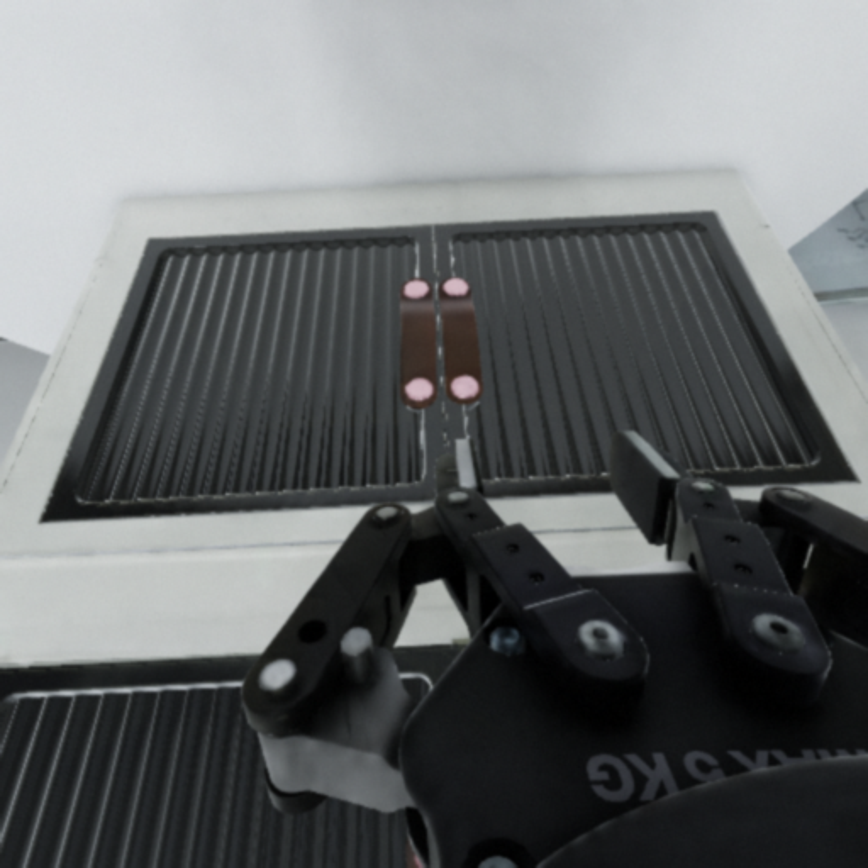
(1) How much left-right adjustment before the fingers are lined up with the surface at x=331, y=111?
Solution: left 10.0 centimeters
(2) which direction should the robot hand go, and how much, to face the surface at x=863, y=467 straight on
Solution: right 17.1 centimeters and down 2.8 centimeters
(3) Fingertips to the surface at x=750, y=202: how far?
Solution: 29.4 centimeters
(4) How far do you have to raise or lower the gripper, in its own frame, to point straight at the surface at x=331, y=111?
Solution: up 15.0 centimeters
